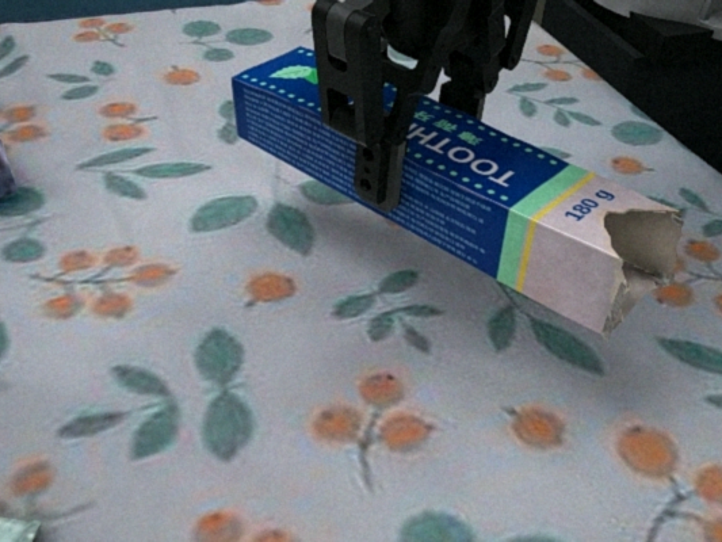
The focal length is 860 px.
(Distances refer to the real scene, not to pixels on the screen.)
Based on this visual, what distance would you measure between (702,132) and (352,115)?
51.6 cm

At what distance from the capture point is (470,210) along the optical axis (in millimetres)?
368

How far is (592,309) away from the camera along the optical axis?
35.2 cm

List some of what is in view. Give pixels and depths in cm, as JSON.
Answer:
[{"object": "blue toothpaste box", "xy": [522, 239], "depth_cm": 35.7}]

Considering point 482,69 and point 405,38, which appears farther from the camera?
point 482,69

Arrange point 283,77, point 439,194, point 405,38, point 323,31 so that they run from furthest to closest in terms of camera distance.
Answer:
1. point 283,77
2. point 439,194
3. point 405,38
4. point 323,31

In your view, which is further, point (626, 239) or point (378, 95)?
point (626, 239)

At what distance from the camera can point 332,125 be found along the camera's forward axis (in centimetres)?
35.6

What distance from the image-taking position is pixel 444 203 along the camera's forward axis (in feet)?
1.236

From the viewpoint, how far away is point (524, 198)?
35.9 cm

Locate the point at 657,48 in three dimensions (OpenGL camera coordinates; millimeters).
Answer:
(230, 173, -668)

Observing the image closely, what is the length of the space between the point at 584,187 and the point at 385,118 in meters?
0.090

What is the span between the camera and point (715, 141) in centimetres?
77.6

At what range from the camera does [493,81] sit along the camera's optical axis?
0.407m

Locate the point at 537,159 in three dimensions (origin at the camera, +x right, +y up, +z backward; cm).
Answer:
(7.9, 5.0, -38.4)

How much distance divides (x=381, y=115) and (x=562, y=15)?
48.0 centimetres

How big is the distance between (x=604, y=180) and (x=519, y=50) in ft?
0.278

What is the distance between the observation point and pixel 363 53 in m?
0.319
